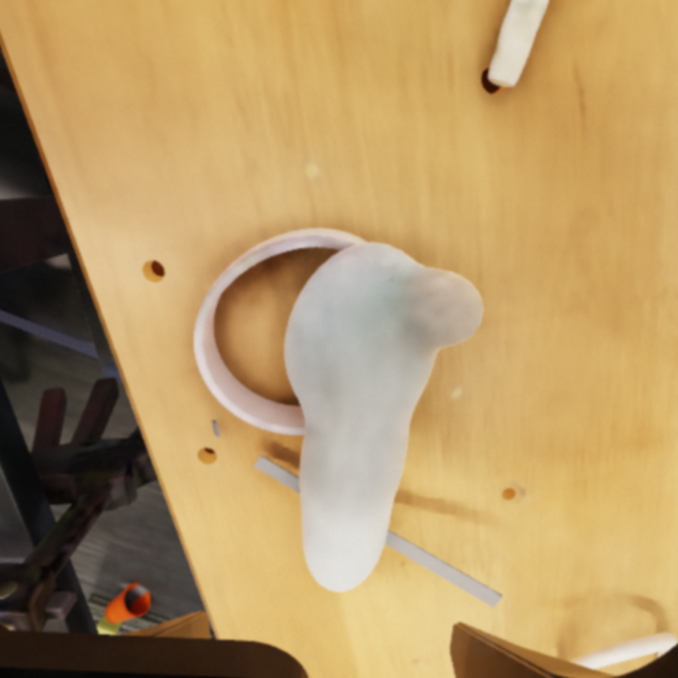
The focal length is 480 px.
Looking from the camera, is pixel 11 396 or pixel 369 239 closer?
pixel 369 239

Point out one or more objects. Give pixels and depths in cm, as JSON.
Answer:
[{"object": "hand controller", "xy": [340, 333], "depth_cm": 14.5}]

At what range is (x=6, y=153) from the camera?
854 mm

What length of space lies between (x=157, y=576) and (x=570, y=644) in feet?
3.862

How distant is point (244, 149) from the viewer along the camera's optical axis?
0.165 meters

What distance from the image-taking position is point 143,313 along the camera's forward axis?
0.183 metres

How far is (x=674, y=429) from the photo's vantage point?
19.8cm

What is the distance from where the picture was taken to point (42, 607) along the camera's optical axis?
0.190 metres

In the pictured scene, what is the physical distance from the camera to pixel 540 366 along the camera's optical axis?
0.190 m

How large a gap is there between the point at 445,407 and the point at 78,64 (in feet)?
0.573

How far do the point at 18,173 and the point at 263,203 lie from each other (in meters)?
0.918

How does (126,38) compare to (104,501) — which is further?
(104,501)

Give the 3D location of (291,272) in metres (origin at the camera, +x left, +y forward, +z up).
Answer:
(0.018, 0.178, 0.024)

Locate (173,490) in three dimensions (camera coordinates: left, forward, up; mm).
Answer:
(74, 209, -68)

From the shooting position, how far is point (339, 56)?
15.6 centimetres

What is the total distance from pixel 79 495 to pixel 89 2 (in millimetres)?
226

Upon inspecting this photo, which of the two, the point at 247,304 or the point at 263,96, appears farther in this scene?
the point at 247,304

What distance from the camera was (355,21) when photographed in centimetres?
15.3
